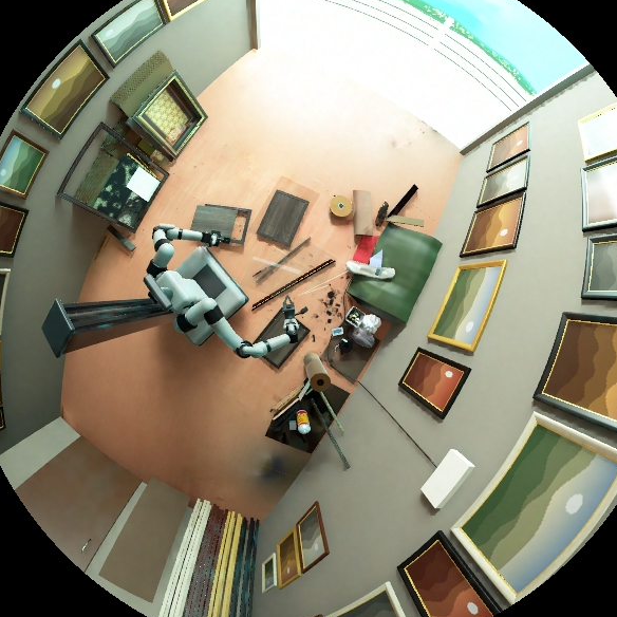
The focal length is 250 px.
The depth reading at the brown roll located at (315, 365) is 1.43 m.
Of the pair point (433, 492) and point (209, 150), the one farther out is point (209, 150).
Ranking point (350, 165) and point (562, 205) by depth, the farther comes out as point (350, 165).
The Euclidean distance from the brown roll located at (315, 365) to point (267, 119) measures 1.89 m.
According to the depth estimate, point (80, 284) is 1.48 m from the camera.
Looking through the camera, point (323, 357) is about 1.73 m away.
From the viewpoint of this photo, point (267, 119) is 1.57 m away.
